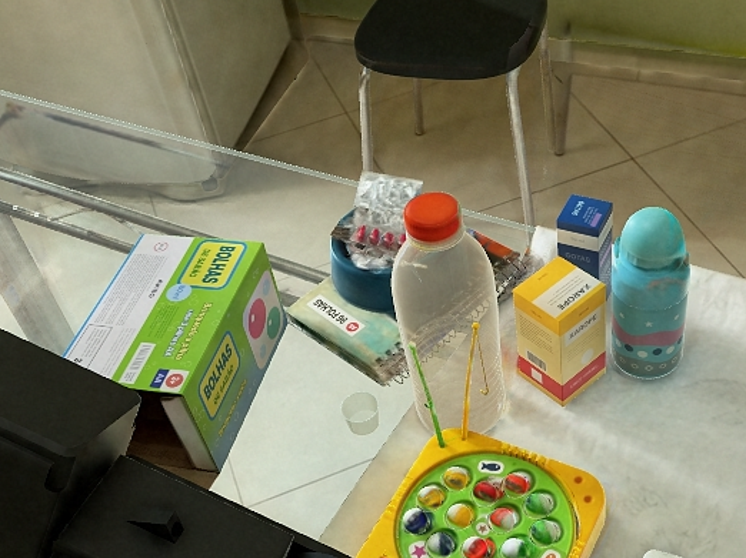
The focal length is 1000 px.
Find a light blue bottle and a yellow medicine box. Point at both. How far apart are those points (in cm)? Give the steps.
Light blue bottle: at (646, 346), depth: about 87.4 cm
Yellow medicine box: at (578, 311), depth: about 83.0 cm
Gap in the image plane: about 7.3 cm
Depth gap = 87.4 - 83.0 = 4.4 cm
Total distance = sqrt(gap in the image plane^2 + depth gap^2) = sqrt(7.3^2 + 4.4^2) = 8.5 cm
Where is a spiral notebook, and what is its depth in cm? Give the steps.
Location: (383, 360)
Edges: (338, 356), (369, 311)
Apparent size = sqrt((369 - 338)^2 + (356 - 311)^2) = 55 px
Real size: about 5.4 cm
Distance from the camera = focal length * real size / apparent size = 1000 * 5.4 / 55 = 98.2 cm
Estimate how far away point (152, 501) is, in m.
0.505
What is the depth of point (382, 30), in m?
2.025
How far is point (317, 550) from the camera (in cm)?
52.2
